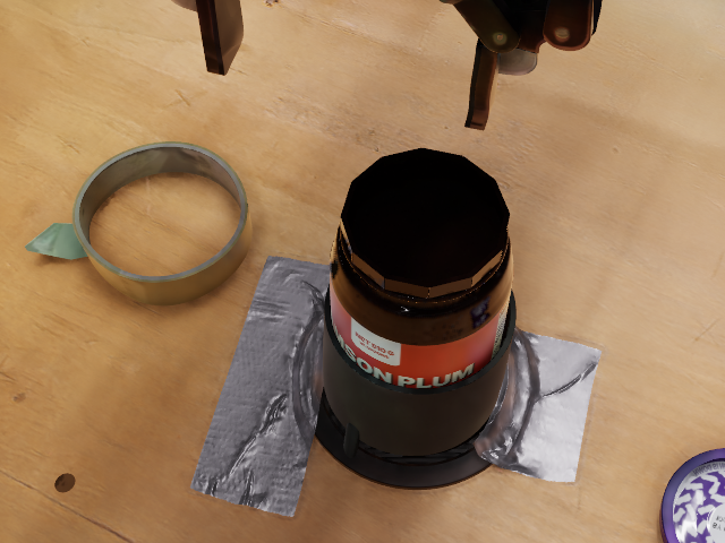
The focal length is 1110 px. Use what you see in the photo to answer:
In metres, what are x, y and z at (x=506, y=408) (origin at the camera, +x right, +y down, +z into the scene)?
(0.065, 0.062, 0.494)

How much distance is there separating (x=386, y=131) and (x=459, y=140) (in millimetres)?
39

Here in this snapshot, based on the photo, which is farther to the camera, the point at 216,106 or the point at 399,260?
the point at 216,106

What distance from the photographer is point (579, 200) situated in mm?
563

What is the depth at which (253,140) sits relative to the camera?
1.917 feet

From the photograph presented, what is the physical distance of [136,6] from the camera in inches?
25.03

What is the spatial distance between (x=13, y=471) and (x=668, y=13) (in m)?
0.429

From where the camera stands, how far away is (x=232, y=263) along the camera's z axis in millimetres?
531

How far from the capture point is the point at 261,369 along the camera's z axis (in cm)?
51.4

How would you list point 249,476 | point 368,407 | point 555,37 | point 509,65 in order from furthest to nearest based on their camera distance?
point 249,476
point 368,407
point 509,65
point 555,37

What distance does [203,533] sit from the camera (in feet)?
1.554

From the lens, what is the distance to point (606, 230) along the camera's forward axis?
553mm

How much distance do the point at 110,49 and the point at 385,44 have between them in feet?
0.506

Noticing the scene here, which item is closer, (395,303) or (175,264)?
(395,303)

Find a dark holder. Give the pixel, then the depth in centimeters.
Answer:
(374,410), 45.4 centimeters

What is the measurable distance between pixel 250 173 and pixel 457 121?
0.373ft

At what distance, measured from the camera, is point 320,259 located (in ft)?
1.789

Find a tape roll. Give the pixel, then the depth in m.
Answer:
(179, 158), 0.559 m

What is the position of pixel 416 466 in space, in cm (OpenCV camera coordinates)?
(2.4, 8.6, 48.4)
